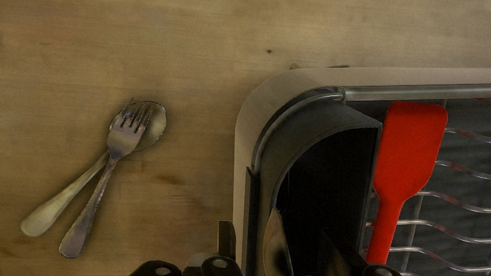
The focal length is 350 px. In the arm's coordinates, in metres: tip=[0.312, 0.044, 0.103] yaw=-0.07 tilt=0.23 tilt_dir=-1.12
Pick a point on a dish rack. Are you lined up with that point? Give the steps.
Dish rack: pixel (291, 85)
Spot straight below the gripper: (269, 227)
Gap right in the image ≈ 0.027 m
Gap up in the image ≈ 0.054 m
Image right, in the arm's axes = (cos(yaw), sin(yaw)) = (cos(-0.07), sin(-0.07)) = (0.998, -0.070)
Image up, in the arm's axes = (-sin(yaw), cos(yaw)) = (0.070, 0.998)
Move = gap right · image right + gap up · image up = 0.027 · (0.998, -0.070) + 0.054 · (0.070, 0.998) = (0.031, 0.052) m
Target = tip + move = (0.312, 0.044) + (0.031, 0.052) = (0.343, 0.096) m
Length of the move = √(0.031² + 0.052²) = 0.061 m
Lined up (within 0.02 m)? 0.061 ≥ 0.02, so no
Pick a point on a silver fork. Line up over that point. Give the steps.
Silver fork: pixel (78, 231)
Spot straight below the gripper: (269, 227)
Gap right in the image ≈ -0.140 m
Gap up in the image ≈ -0.118 m
Image right, in the arm's axes = (cos(yaw), sin(yaw)) = (cos(-0.07), sin(-0.07)) = (0.998, -0.070)
Image up, in the arm's axes = (-sin(yaw), cos(yaw)) = (0.070, 0.998)
Move = gap right · image right + gap up · image up = -0.140 · (0.998, -0.070) + (-0.118) · (0.070, 0.998) = (-0.148, -0.108) m
Target = tip + move = (0.312, 0.044) + (-0.148, -0.108) = (0.164, -0.064) m
Length of the move = √((-0.148)² + (-0.108)²) = 0.183 m
Already lined up (within 0.02 m)? 0.183 ≥ 0.02, so no
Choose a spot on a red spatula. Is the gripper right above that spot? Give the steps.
Red spatula: pixel (417, 129)
Spot straight below the gripper: (269, 227)
Gap right in the image ≈ 0.147 m
Gap up in the image ≈ 0.013 m
Image right, in the arm's axes = (cos(yaw), sin(yaw)) = (cos(-0.07), sin(-0.07)) = (0.998, -0.070)
Image up, in the arm's axes = (-sin(yaw), cos(yaw)) = (0.070, 0.998)
Move = gap right · image right + gap up · image up = 0.147 · (0.998, -0.070) + 0.013 · (0.070, 0.998) = (0.148, 0.003) m
Target = tip + move = (0.312, 0.044) + (0.148, 0.003) = (0.460, 0.047) m
Length of the move = √(0.148² + 0.003²) = 0.148 m
Lined up (within 0.02 m)? 0.148 ≥ 0.02, so no
